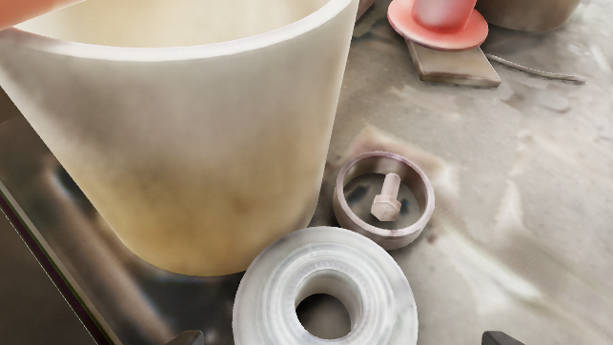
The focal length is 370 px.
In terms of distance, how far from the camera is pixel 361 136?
0.158 m

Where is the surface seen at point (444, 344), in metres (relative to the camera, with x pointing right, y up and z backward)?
(0.042, -0.051, -0.112)

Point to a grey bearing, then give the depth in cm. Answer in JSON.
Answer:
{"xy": [337, 261], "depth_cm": 10.3}

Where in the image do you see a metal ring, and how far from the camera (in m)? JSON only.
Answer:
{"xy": [368, 164], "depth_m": 0.141}

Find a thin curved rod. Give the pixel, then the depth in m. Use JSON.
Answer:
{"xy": [537, 73], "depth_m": 0.186}

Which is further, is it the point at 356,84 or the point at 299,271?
the point at 356,84

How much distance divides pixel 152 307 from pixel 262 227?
4.5 centimetres

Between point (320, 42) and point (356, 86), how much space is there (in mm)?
119

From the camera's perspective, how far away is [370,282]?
0.101 metres

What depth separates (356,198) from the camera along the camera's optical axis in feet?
0.460

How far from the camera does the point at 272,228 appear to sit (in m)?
0.105

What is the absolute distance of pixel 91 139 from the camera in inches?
2.63

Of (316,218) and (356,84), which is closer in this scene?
(316,218)

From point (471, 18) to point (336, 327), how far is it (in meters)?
0.181

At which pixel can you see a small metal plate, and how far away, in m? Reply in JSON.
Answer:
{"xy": [435, 71], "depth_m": 0.178}

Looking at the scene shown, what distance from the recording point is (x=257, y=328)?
9.7 centimetres

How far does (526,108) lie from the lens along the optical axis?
17.4 centimetres

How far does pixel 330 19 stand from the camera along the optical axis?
6.0 cm

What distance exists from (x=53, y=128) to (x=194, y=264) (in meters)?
0.056

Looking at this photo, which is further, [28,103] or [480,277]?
[480,277]

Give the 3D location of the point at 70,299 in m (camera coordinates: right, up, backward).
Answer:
(-0.063, -0.034, -0.105)

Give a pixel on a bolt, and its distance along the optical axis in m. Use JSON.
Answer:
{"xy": [383, 212], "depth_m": 0.130}
